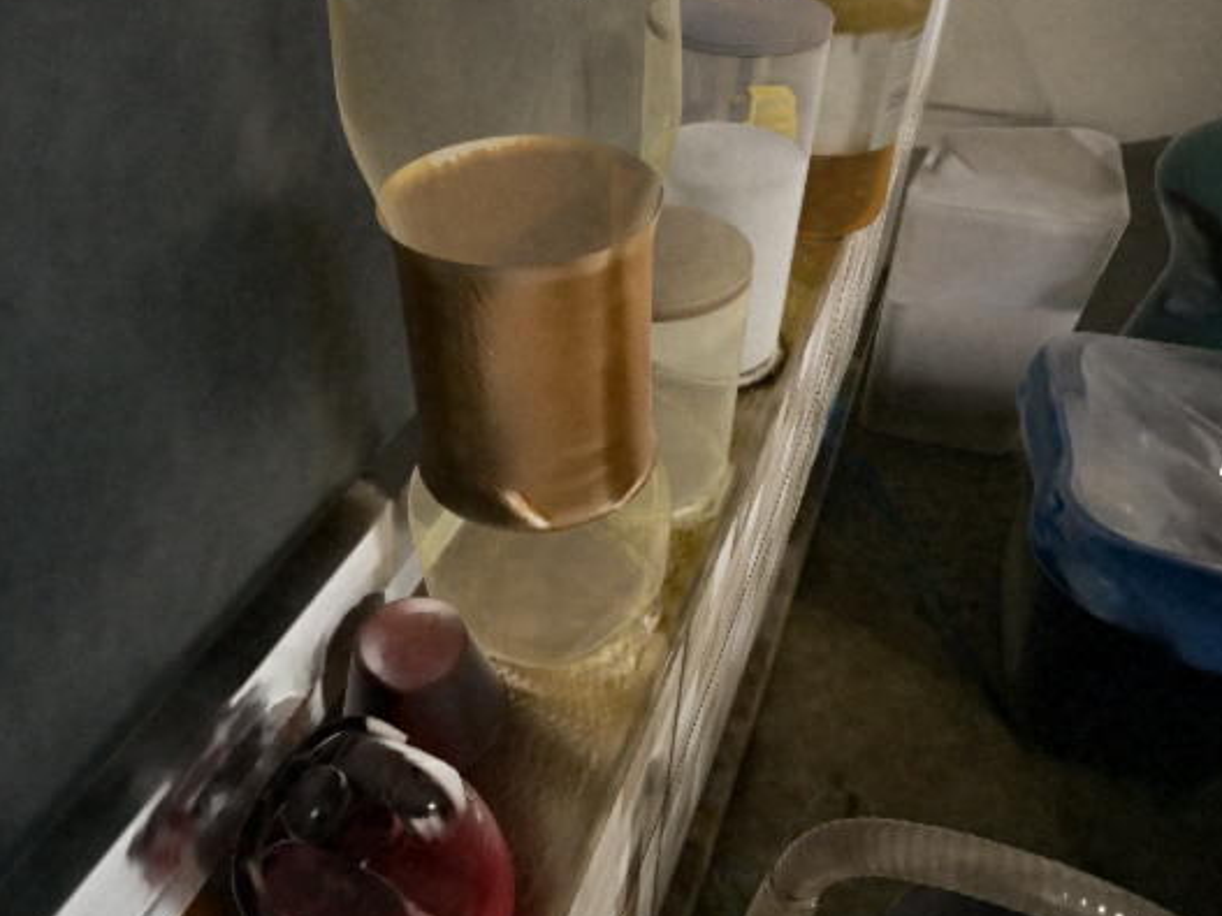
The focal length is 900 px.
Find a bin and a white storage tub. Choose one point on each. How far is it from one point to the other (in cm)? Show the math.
Bin: pixel (1109, 648), depth ≈ 55.3 cm
White storage tub: pixel (1007, 205), depth ≈ 74.3 cm
Gap in the image plane ≈ 32.8 cm
Depth gap = 74.3 - 55.3 = 19.0 cm
Distance = √(gap in the image plane² + depth gap²) = √(32.8² + 19.0²) = 37.9 cm
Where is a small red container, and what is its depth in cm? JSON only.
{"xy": [372, 891], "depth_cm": 16.4}
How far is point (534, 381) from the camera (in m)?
0.181
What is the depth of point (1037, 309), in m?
0.767
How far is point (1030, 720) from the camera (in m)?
0.640
